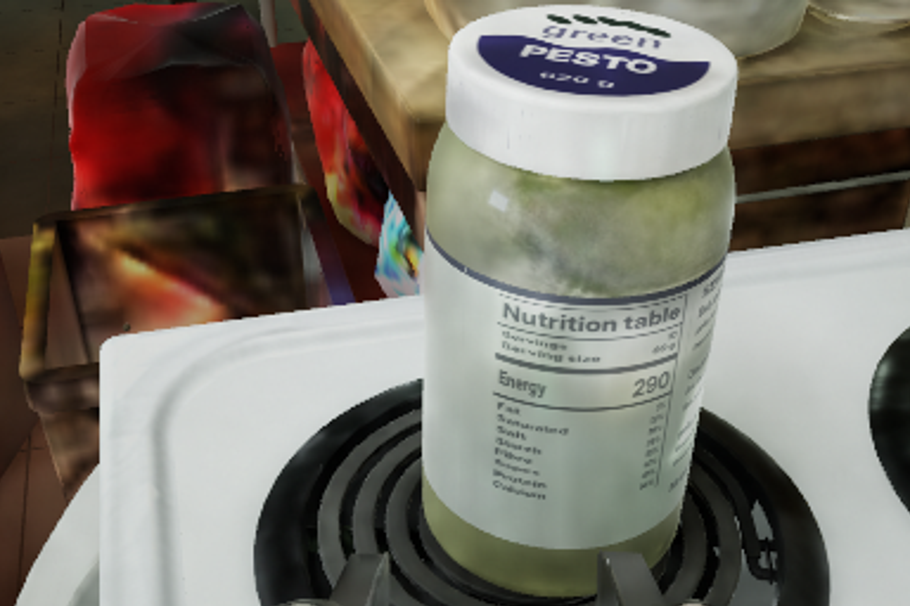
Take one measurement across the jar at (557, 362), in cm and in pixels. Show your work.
Actual size ≈ 8.0 cm
Edges: (424, 351), (705, 375)
Size in the image = √((705 − 424)² + (375 − 351)²) = 282 px
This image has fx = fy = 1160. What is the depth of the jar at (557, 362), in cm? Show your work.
Distance = focal length × actual size ÷ size in the image = 1160 × 8.0 ÷ 282 = 32.9 cm
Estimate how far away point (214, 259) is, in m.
0.874
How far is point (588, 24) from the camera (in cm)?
31.6
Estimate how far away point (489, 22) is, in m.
0.314
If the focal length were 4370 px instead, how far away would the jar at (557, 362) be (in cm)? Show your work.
Distance = focal length × actual size ÷ size in the image = 4370 × 8.0 ÷ 282 = 124.0 cm
